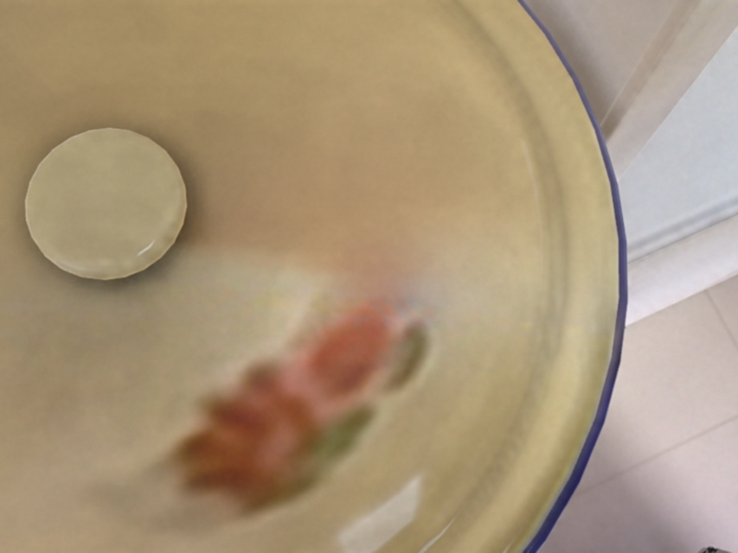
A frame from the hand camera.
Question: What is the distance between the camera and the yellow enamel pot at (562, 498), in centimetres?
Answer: Approximately 17.3 cm.

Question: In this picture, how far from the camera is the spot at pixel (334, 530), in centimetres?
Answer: Approximately 16.5 cm.

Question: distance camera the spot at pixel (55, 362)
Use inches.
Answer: Approximately 6.6 in.

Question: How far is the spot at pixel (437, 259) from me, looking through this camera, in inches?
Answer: Approximately 6.9 in.

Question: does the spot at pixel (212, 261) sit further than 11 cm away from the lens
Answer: Yes.

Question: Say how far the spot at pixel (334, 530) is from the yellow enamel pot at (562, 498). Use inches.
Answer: Approximately 2.1 in.

